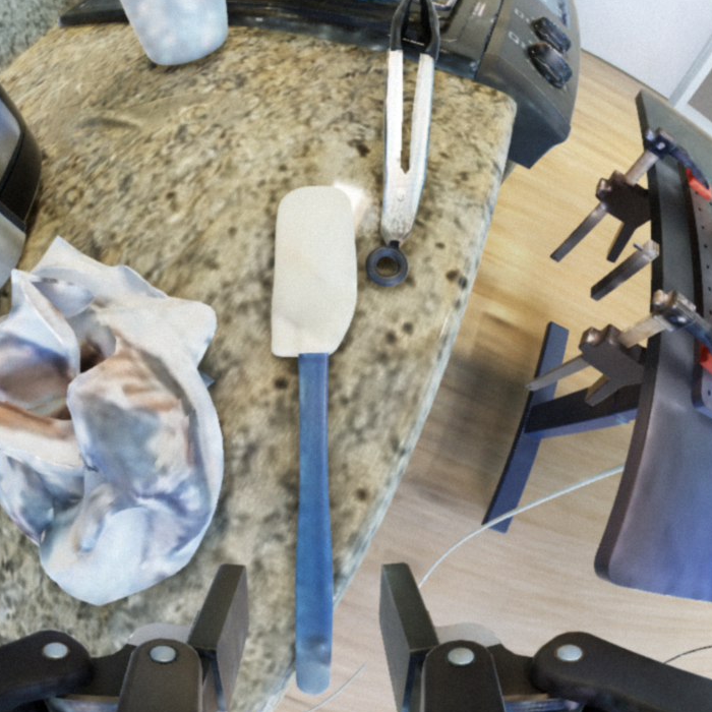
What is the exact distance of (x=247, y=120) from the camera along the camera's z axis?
0.233m

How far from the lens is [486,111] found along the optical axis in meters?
0.248

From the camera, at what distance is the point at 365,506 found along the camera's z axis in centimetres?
17.6

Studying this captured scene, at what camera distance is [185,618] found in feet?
0.505

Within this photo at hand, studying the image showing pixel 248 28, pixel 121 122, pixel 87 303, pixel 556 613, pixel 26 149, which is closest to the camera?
pixel 87 303

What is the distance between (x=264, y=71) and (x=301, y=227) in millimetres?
169

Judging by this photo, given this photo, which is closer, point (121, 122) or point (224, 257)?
point (224, 257)

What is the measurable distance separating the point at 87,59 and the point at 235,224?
1.045 feet

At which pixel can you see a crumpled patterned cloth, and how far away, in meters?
(109, 442), 0.109 meters

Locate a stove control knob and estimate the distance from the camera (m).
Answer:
(551, 65), 0.272 m

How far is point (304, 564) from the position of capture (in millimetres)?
161

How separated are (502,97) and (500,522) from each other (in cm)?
94.1

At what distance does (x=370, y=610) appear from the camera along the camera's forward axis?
0.909m

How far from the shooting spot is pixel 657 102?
0.355 metres

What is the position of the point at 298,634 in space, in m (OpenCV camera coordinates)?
(-0.023, 0.132, 0.153)

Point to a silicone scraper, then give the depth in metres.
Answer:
[315, 258], 0.195 metres

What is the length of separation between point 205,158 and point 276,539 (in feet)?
0.760

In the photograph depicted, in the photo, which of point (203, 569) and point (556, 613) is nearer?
point (203, 569)

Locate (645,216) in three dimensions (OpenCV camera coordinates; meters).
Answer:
(0.364, -0.160, 0.375)

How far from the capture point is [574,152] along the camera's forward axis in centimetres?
136.6
